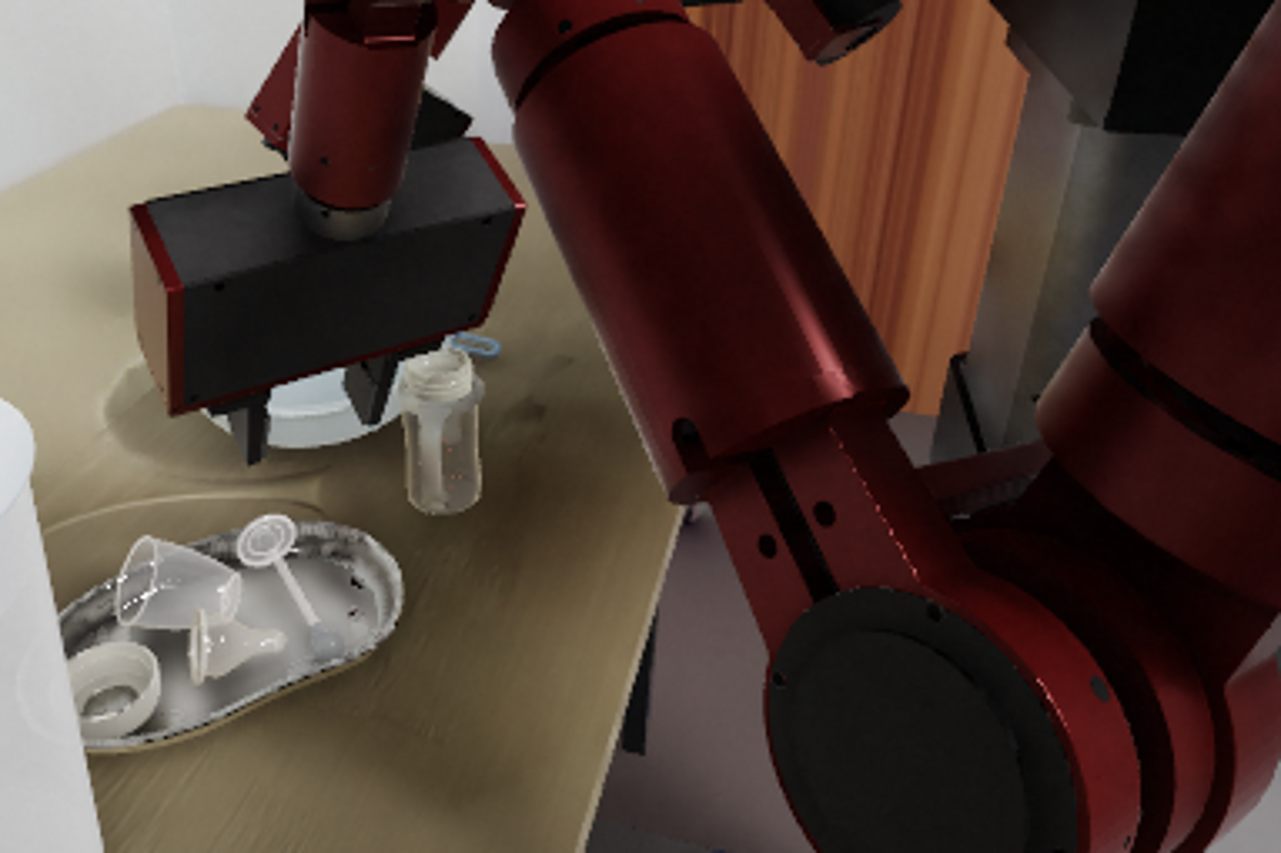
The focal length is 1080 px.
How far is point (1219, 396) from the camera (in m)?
0.200
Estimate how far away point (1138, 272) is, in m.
0.218
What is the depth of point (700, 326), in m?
0.248
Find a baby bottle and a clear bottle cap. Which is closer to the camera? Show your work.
Baby bottle: at (456, 399), depth ≈ 63.5 cm
Clear bottle cap: at (152, 590), depth ≈ 56.0 cm
Depths: 56.0 < 63.5
Answer: clear bottle cap
